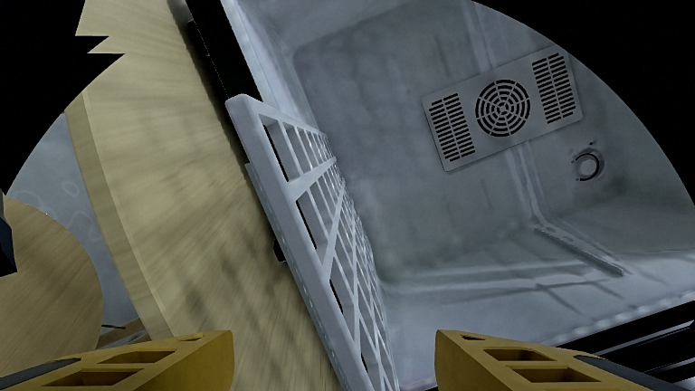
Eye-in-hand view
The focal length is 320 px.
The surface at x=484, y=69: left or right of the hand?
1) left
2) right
2
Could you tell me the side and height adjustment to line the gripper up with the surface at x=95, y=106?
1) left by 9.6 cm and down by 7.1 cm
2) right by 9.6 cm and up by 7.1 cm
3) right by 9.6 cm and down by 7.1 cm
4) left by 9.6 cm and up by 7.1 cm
4
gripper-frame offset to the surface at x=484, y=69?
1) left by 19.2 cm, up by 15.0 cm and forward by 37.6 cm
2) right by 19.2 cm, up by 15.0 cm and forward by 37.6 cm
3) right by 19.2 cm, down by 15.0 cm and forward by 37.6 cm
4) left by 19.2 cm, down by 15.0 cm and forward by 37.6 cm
2
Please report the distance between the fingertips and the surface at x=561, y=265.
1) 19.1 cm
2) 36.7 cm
2
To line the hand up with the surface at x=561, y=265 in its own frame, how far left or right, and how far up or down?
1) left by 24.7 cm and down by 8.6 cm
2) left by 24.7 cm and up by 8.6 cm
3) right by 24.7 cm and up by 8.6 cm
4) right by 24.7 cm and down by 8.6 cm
4
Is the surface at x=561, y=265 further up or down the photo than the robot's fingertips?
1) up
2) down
1
